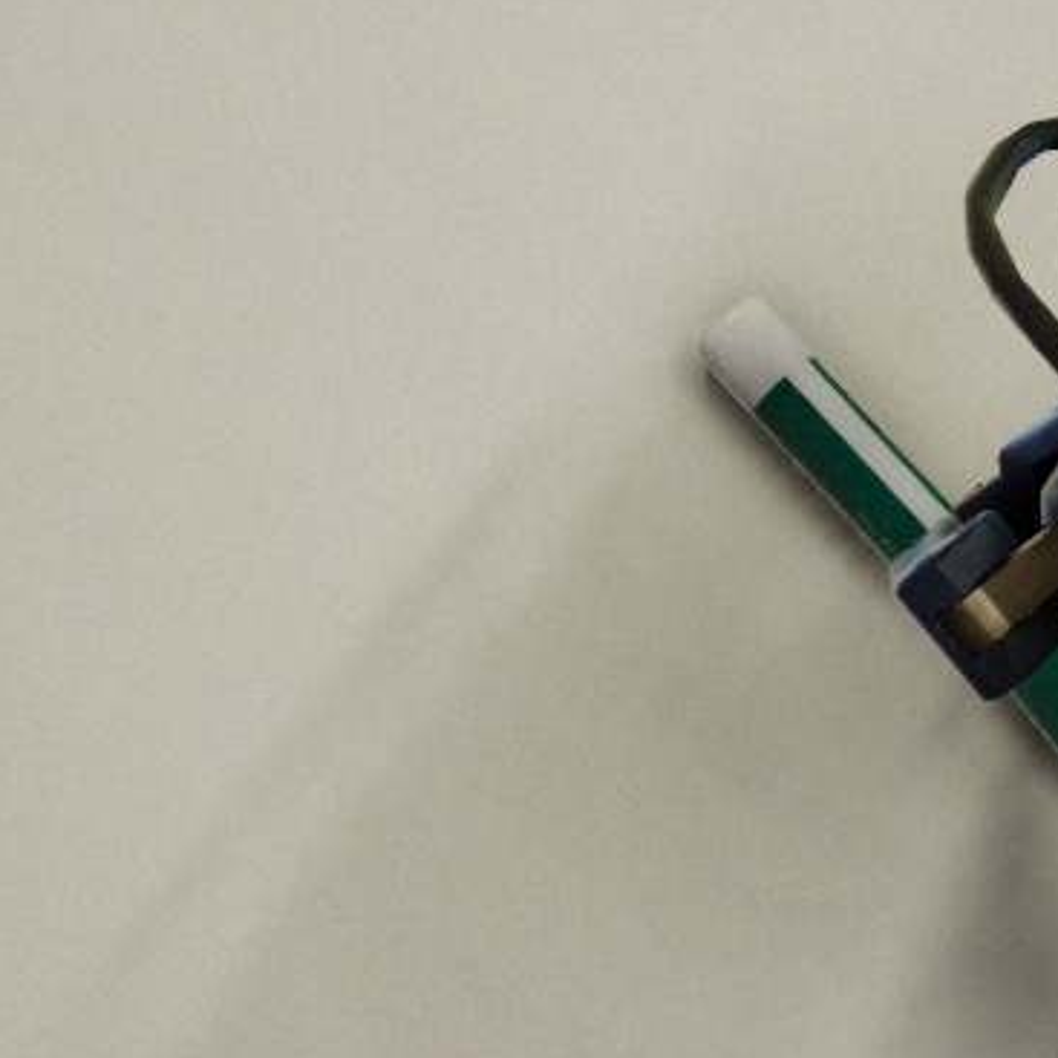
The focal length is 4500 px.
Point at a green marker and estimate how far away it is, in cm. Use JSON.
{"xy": [814, 413], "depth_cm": 92.4}
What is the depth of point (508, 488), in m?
0.922
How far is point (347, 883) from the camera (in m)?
0.887
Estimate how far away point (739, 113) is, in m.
0.963
